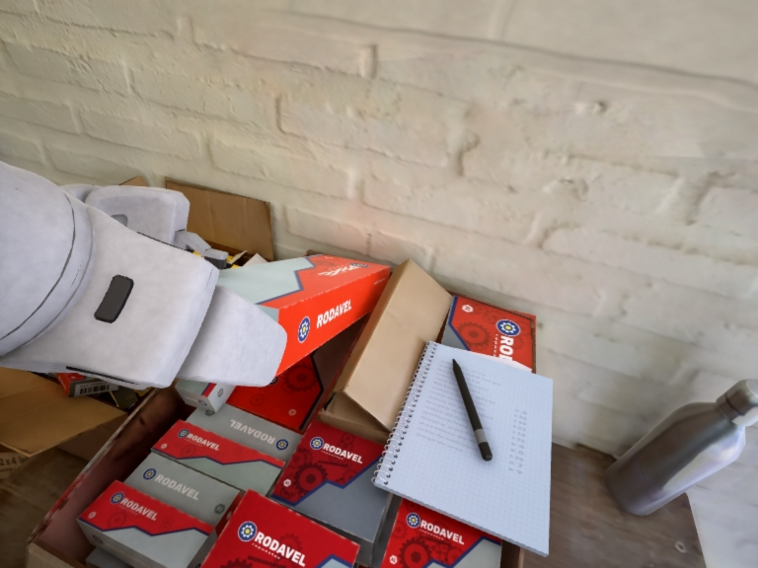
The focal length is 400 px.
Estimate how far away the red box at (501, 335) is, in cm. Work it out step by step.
Real span: about 12.2 cm
Endpoints: (447, 319), (531, 345)
Apparent span = sqrt((531 - 447)^2 + (345 - 319)^2) = 88 px
Distance from the camera = focal length * real span / apparent span = 400 * 12.2 / 88 = 55.5 cm
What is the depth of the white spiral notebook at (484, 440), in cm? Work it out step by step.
Real span: about 16.6 cm
Endpoints: (400, 406), (550, 467)
Apparent span = sqrt((550 - 400)^2 + (467 - 406)^2) = 162 px
Distance from the camera = focal length * real span / apparent span = 400 * 16.6 / 162 = 41.0 cm
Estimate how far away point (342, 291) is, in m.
0.453
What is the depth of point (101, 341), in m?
0.176
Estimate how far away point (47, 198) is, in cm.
17.3
